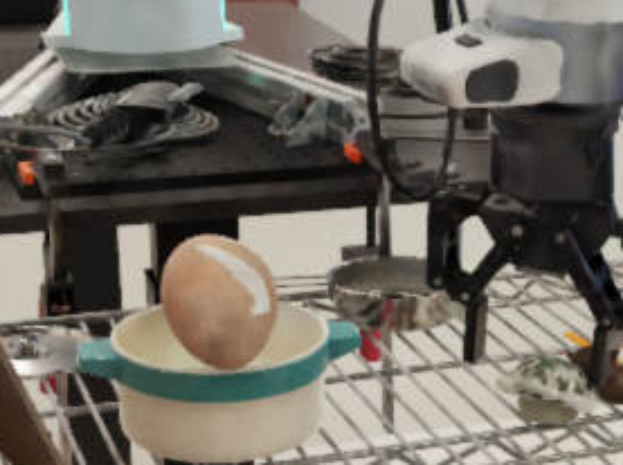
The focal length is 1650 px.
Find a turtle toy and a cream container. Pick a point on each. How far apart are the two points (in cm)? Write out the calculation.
Turtle toy: pixel (552, 403), depth ≈ 98.2 cm
Cream container: pixel (187, 412), depth ≈ 90.7 cm
Difference across the image ≈ 20.4 cm
Depth difference = 98.2 − 90.7 = 7.5 cm
Total distance = √(difference across the image² + depth difference²) = √(20.4² + 7.5²) = 21.7 cm
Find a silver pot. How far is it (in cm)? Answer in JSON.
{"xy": [392, 286], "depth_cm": 120.9}
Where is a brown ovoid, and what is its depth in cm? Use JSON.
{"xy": [228, 286], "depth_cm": 89.4}
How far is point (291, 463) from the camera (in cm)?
93.9
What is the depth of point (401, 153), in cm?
146.0
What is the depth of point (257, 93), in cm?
155.6
